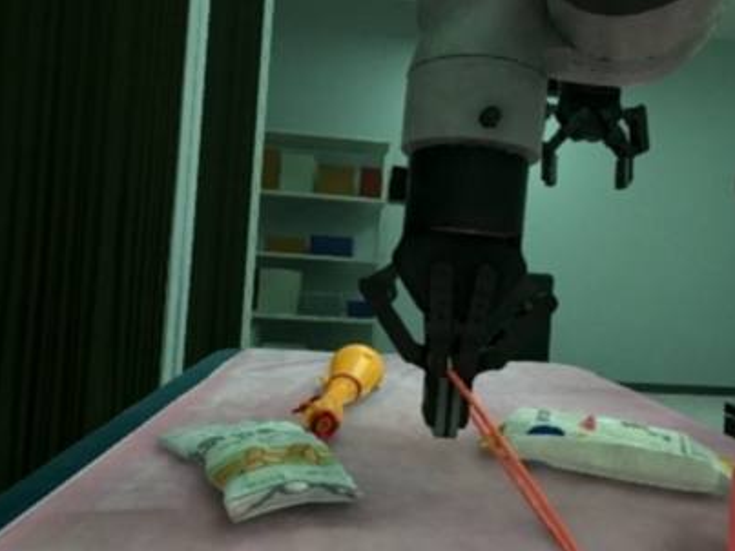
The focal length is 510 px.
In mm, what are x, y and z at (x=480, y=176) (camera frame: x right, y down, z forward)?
(64, -56, 283)

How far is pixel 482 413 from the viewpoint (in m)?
0.276

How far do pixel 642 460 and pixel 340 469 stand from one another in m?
0.264

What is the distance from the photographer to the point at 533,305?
1.022 ft

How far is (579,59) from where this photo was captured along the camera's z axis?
29.1cm

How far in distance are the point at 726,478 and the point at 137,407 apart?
1.948 feet

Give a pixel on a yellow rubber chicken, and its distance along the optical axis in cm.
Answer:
(358, 380), 65.9 cm

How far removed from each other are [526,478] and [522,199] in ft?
0.503

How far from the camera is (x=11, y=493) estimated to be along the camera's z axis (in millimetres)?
388

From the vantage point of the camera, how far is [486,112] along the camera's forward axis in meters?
0.267

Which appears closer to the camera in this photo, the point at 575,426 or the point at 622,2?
the point at 622,2

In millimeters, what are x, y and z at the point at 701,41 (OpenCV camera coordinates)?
(185, -130, 270)

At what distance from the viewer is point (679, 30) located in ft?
0.789

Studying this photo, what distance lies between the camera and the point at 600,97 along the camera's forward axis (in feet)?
2.009

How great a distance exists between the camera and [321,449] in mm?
424

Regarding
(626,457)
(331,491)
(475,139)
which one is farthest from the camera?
(626,457)

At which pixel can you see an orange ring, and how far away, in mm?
(569, 544), 258 mm

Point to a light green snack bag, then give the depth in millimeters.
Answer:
(279, 466), 381 millimeters

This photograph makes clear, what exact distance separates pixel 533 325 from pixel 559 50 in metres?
0.162

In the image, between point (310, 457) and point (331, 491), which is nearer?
point (331, 491)
